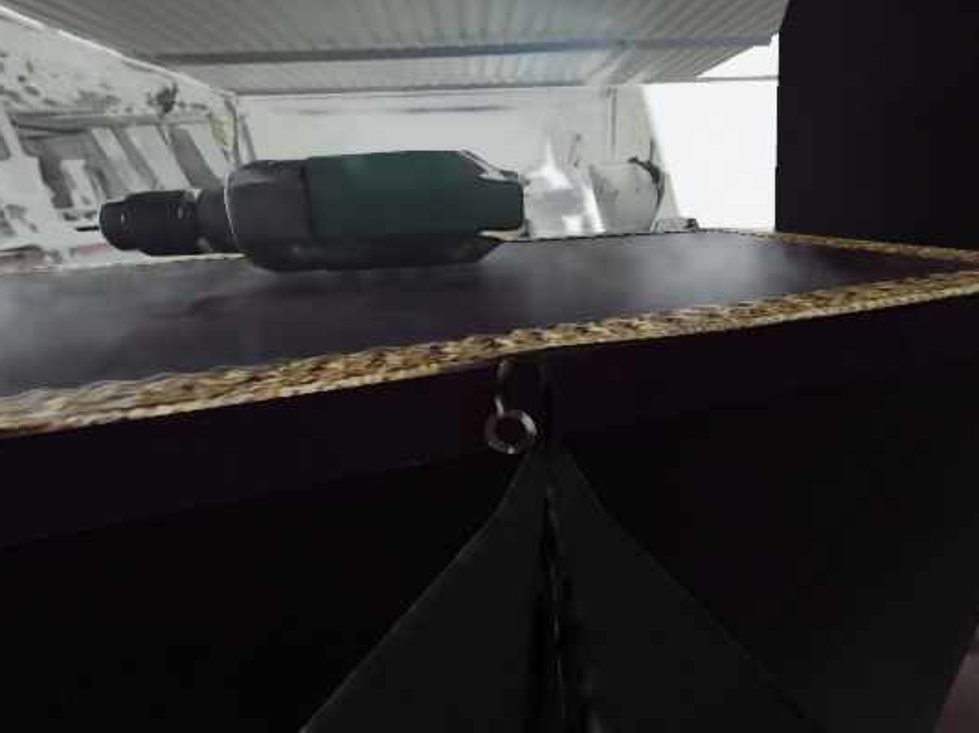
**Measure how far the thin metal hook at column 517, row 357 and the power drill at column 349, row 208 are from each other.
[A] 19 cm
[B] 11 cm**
[A] 19 cm

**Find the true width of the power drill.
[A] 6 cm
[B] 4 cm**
[A] 6 cm

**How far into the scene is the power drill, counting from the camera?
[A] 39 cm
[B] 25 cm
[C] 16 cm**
[B] 25 cm

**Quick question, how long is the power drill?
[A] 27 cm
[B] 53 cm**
[A] 27 cm

